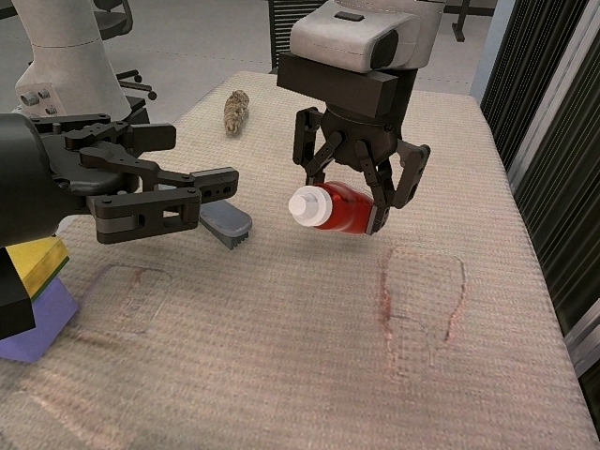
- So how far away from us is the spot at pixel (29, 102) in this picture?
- 66.9 cm
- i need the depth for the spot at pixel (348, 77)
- 26.0 cm
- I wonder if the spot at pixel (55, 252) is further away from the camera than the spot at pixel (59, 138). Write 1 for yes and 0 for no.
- 1
